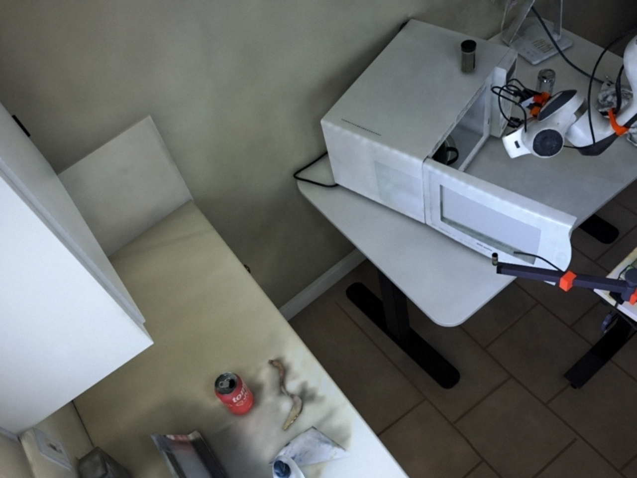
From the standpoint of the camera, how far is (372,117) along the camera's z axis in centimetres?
182.4

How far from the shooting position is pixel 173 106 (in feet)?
5.486

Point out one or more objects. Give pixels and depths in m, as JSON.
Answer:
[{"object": "wavy slender stick", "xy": [298, 402], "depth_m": 1.467}, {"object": "whitish angular sheet", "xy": [315, 440], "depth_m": 1.399}, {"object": "red soda can", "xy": [239, 393], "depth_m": 1.403}]

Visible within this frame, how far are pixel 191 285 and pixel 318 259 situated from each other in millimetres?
952

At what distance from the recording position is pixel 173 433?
4.866 feet

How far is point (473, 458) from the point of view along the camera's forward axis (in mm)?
2243

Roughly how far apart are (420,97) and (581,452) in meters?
1.385

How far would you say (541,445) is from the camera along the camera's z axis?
2.227 m

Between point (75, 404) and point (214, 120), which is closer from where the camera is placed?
point (75, 404)

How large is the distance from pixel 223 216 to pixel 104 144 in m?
0.550

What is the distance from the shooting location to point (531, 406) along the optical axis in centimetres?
231.1

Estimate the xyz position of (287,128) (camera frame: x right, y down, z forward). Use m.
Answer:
(-0.101, -0.360, 2.004)

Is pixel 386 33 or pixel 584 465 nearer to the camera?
pixel 386 33

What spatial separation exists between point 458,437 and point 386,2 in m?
1.558

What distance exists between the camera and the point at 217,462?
1.418 metres

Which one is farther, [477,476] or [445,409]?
[445,409]

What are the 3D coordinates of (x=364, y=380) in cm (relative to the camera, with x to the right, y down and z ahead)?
(18.6, 57.1, 248.3)

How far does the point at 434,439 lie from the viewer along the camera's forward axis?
230.3cm
